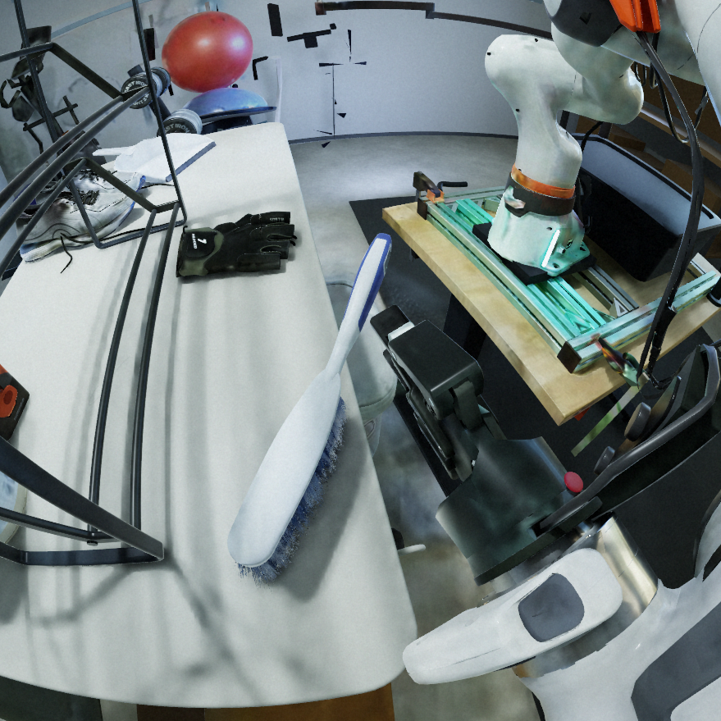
In camera coordinates, the black glove near (244, 237) has a depth of 48.4 cm.
From the lens, the black wire rack near (61, 494) is about 14.7 cm away.
Seen from the camera, the surface at (46, 321) lies at a depth of 43.0 cm.
The surface at (143, 491) appears at a camera distance of 28.6 cm.
Between the surface at (611, 687) and the surface at (404, 492), the more distant from the lens is the surface at (404, 492).
In camera coordinates, the surface at (293, 650) has a depth of 21.3 cm.
In camera coordinates, the surface at (677, 321) has a depth of 63.1 cm.
